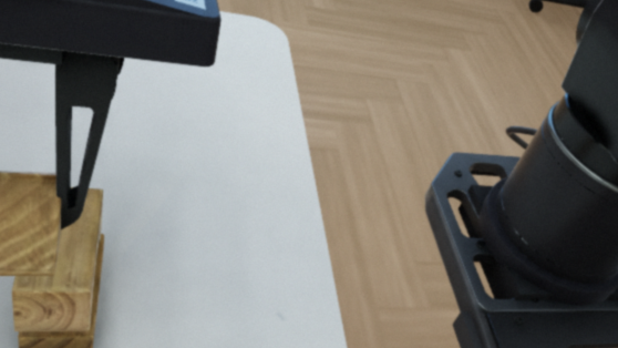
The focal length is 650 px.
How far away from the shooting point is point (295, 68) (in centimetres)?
187.4

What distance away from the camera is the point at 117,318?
0.326 metres

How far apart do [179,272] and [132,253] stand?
2.7 centimetres

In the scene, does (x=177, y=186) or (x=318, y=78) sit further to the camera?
(x=318, y=78)

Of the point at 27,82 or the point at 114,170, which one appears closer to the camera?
the point at 114,170

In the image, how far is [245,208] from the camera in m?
0.396

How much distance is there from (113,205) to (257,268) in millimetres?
87

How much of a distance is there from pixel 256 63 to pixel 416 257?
40.14 inches

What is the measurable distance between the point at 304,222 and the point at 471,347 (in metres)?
0.128

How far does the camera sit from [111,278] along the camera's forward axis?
0.342m

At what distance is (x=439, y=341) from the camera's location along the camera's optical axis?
1296 mm

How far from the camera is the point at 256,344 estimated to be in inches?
13.08

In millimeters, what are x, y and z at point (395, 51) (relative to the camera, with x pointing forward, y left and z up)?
(2086, -284, 399)

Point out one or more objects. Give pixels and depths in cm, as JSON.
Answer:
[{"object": "wooden building block", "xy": [21, 203], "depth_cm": 22.8}]

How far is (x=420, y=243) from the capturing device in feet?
4.867

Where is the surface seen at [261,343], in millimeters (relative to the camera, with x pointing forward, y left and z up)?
(333, 23, -85)

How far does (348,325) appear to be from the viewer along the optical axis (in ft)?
4.191

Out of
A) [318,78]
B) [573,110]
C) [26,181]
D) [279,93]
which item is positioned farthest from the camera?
[318,78]
